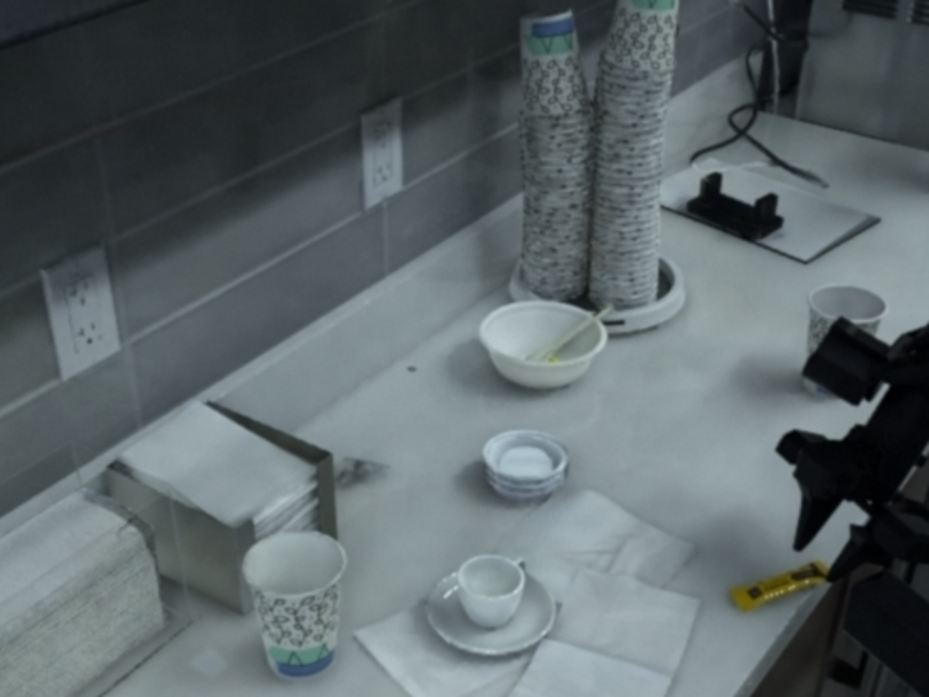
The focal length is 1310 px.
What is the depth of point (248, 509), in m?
1.220
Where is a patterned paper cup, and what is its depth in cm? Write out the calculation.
Position in the image: (288, 583)
Edge pixels: (294, 530), (294, 681)
Span in pixels = 681 - 530 = 151 px
Physical span ≈ 13.6 cm
Depth = focal length * physical span / span in pixels = 1310 * 13.6 / 151 = 118.0 cm
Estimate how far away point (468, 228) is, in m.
1.690
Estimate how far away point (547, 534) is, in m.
1.348
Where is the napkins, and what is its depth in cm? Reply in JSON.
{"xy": [246, 478], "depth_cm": 125.0}
